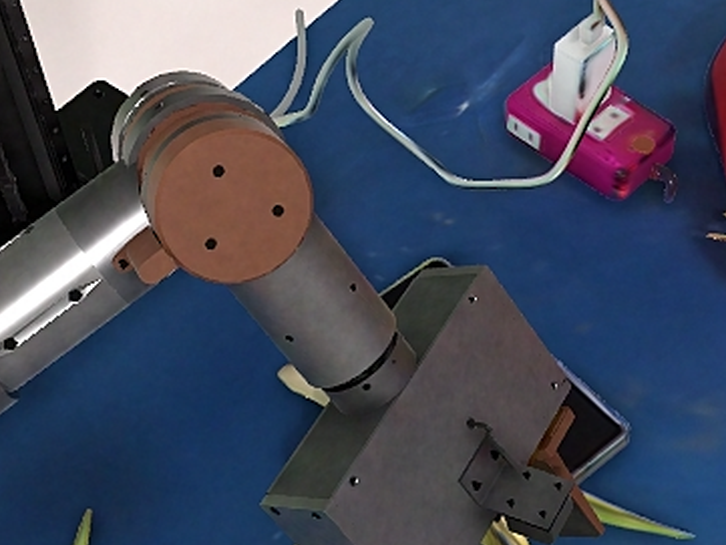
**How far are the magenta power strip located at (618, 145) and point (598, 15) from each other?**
8.6 cm

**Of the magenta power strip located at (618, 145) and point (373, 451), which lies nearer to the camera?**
point (373, 451)

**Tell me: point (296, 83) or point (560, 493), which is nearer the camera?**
point (560, 493)

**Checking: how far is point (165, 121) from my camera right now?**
53.3 cm

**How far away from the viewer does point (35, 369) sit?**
54.0 cm

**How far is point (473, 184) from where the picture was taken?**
86.3 cm

